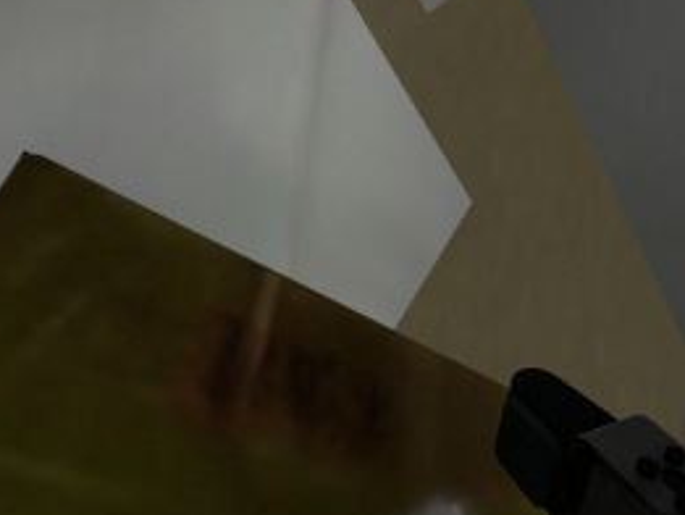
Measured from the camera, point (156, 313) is 9.2cm away.
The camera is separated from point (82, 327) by 8.2cm.
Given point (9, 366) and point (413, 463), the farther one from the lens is point (413, 463).
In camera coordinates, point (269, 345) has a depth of 10.9cm.
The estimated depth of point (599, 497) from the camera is 10.1cm.
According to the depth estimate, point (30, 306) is 7.7cm from the camera.
